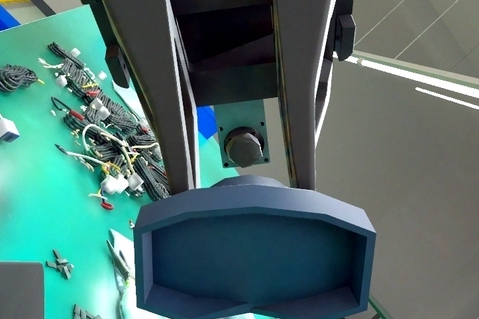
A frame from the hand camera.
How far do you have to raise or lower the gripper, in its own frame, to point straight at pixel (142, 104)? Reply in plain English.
I'd say 2.6 cm up.
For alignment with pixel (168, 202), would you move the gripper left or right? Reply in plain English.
Easy: left.
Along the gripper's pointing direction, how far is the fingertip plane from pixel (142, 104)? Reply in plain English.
10.4 cm.
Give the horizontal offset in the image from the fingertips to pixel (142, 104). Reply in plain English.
I'd say 3.7 cm to the left.
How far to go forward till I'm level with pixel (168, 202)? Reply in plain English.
3.0 cm forward.
